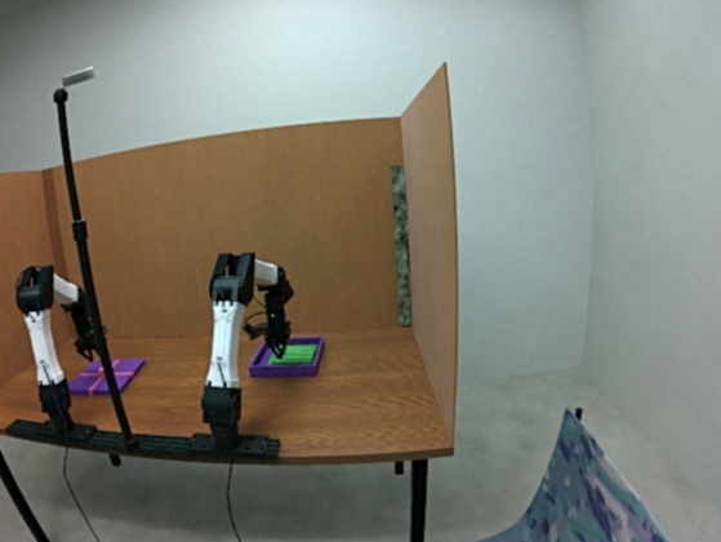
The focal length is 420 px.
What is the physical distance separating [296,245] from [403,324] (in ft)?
1.678

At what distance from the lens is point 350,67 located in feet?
7.144

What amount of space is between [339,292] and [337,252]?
15.5 centimetres

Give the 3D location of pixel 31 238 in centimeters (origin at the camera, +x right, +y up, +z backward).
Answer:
(-139.5, 14.2, -141.6)

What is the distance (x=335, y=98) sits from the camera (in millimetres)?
2219

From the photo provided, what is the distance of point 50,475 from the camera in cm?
165.3

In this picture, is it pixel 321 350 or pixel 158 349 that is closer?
pixel 321 350

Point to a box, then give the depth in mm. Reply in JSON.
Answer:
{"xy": [262, 355], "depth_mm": 1426}

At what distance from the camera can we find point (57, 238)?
155.4 cm

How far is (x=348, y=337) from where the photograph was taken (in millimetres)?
1581

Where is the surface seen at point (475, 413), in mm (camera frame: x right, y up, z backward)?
(656, -804, -2251)

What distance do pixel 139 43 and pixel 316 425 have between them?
2439 millimetres

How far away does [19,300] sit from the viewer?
825 mm

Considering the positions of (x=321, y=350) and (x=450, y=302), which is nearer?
(x=450, y=302)

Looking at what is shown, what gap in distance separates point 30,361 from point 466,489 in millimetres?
1948

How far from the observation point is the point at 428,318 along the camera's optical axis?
117.3 centimetres

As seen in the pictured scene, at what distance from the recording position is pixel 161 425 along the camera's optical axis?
3.315ft

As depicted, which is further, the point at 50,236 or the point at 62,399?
the point at 50,236
